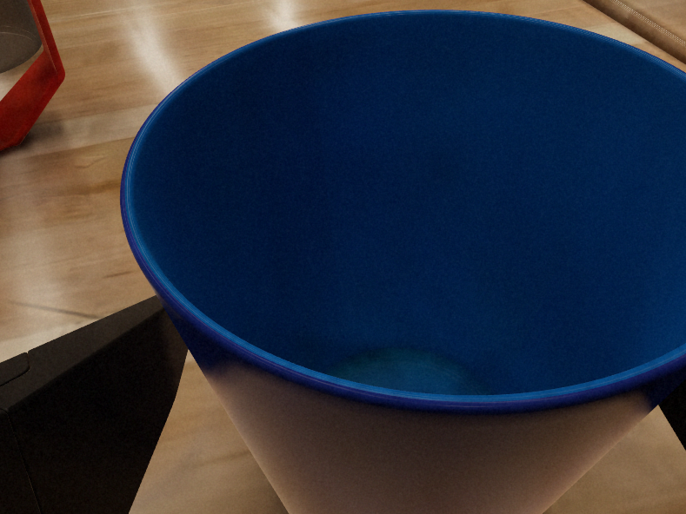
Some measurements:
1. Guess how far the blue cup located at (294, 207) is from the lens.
0.120 metres
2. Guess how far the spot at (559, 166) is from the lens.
0.108 metres
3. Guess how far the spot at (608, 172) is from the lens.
0.100 metres
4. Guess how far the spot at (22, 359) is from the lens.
0.075 metres
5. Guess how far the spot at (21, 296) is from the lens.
0.187 metres
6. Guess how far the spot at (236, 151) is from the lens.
0.102 metres
